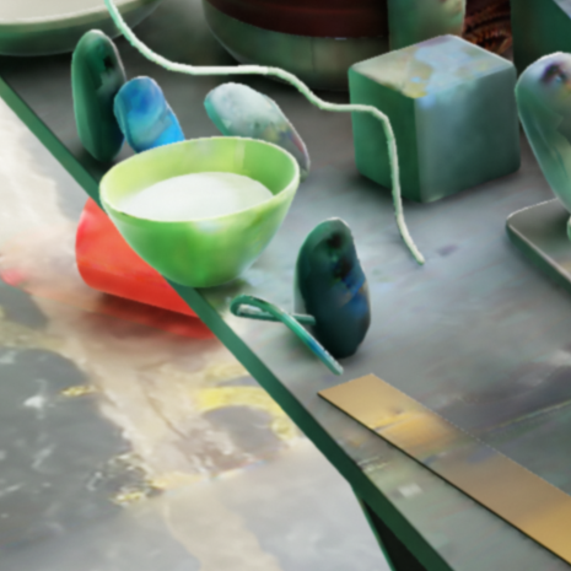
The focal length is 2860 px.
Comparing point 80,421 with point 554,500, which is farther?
point 80,421

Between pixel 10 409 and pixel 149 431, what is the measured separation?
14.4 centimetres

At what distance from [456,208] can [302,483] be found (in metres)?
1.201

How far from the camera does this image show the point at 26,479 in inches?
101.76

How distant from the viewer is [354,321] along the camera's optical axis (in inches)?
49.12

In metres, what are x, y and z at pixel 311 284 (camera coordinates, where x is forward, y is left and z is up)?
(1.251, -0.011, 0.001)

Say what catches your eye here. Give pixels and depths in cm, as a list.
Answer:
- white cable (394, 171): 133.6 cm
- small green bowl (204, 242): 128.0 cm

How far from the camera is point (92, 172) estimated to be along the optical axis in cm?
142.4

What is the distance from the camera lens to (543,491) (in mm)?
1156

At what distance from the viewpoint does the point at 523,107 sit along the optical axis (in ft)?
4.234

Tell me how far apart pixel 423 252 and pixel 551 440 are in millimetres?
168

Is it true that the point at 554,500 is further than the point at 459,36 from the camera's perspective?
No

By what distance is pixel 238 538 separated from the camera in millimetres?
2480

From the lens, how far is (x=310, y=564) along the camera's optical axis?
2.439 m

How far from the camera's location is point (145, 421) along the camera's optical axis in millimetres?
2649

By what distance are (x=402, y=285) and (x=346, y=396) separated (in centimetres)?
9.5

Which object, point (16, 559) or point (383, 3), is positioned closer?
point (383, 3)

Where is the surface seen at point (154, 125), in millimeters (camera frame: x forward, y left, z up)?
(1385, 63, 77)
